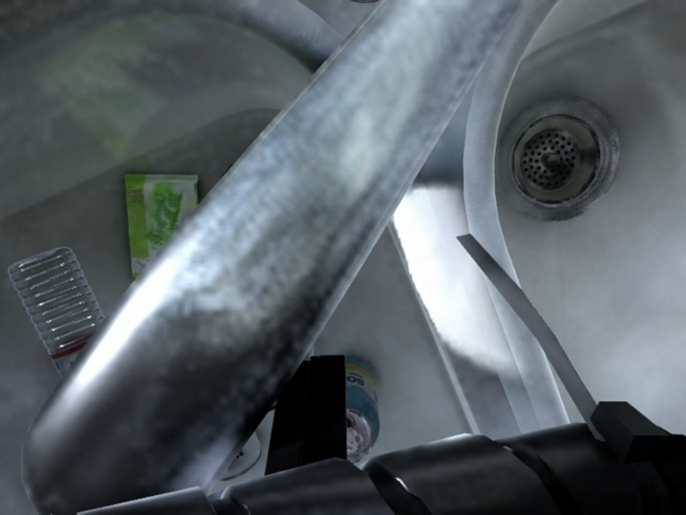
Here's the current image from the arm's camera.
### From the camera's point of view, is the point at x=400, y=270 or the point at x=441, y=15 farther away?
The point at x=400, y=270.

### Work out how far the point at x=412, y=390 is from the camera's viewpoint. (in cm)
Roughly 53.7 centimeters.

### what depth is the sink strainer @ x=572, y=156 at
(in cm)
Roughly 45.6 centimeters.

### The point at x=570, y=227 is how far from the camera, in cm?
Roughly 45.2 centimeters.

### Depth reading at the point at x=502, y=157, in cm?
Roughly 43.8 centimeters.

